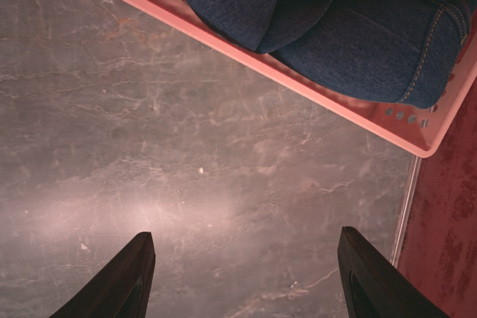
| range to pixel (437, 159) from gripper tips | 407 millimetres |
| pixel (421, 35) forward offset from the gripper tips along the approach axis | 163 millimetres |
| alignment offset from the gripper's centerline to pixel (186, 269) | 68 millimetres left / 206 millimetres down |
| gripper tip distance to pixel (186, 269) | 250 millimetres |
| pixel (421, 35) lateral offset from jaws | 144 millimetres right |
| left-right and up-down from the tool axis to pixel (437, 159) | 279 millimetres right / 152 millimetres down |
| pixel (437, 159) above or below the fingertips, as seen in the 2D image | above |
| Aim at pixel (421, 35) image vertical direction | up |
